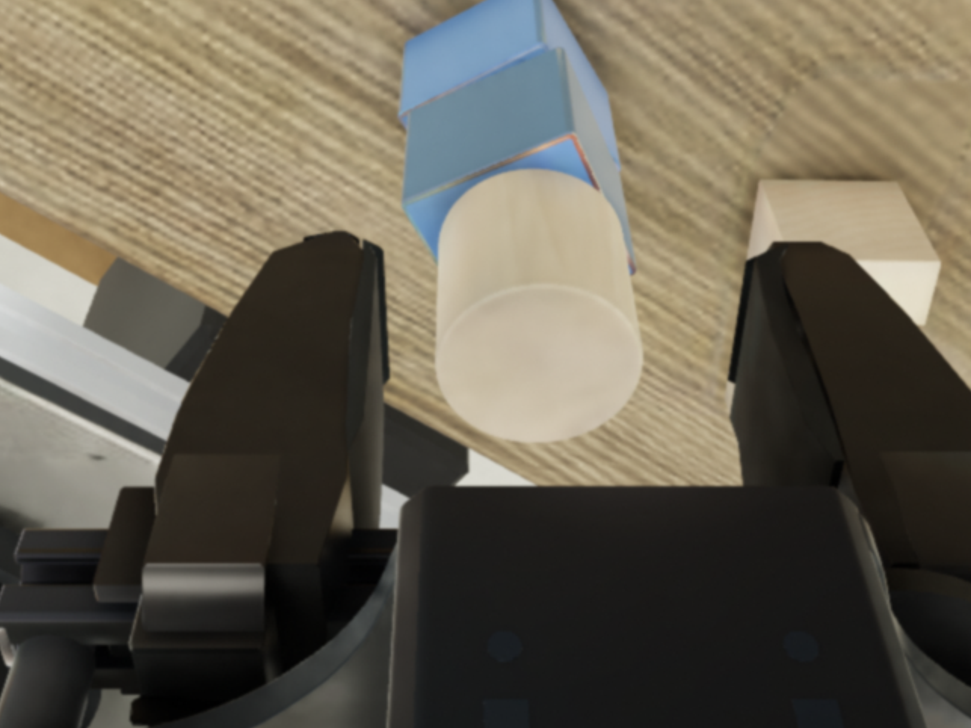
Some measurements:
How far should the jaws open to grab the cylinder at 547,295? 0.028 metres
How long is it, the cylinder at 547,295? 0.041 metres
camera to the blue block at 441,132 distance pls 0.215 metres
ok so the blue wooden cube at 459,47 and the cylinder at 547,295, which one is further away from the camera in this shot the blue wooden cube
